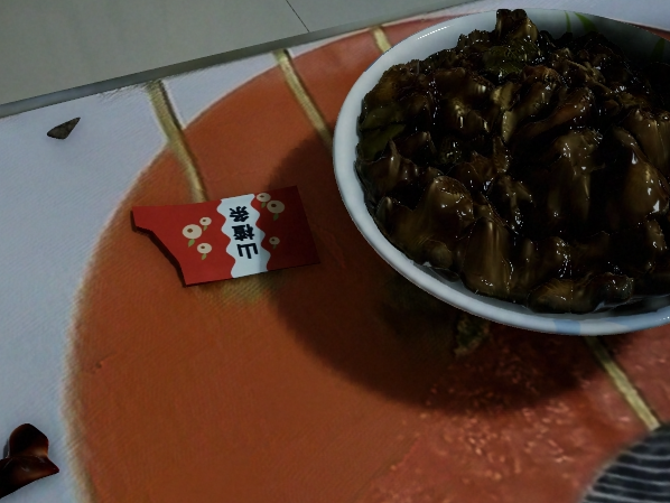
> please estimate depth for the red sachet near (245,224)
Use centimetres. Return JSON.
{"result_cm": 41.2}
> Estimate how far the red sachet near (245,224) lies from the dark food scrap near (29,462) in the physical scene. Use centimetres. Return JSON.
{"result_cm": 14.4}
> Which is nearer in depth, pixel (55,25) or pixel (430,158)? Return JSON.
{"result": "pixel (430,158)"}
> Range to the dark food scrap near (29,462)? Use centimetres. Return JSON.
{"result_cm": 33.0}
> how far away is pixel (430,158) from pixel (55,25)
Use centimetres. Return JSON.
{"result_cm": 114.9}
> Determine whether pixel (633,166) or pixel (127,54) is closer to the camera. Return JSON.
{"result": "pixel (633,166)"}
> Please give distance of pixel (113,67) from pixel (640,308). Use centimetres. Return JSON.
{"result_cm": 110.4}
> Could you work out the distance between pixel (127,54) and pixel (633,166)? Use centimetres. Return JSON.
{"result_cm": 111.2}
